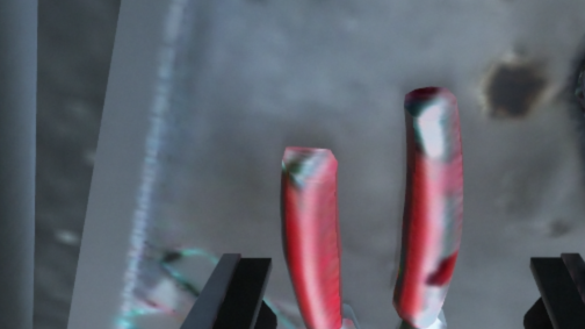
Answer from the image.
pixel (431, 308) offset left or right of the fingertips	Right by 1.0 cm
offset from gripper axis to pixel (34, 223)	Left by 10.6 cm / up by 0.3 cm
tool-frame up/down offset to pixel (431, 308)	Down by 1.9 cm
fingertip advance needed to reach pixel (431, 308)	1.3 cm
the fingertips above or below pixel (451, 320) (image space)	Above
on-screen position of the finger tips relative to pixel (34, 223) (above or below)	Below
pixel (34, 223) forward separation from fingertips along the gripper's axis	2.3 cm
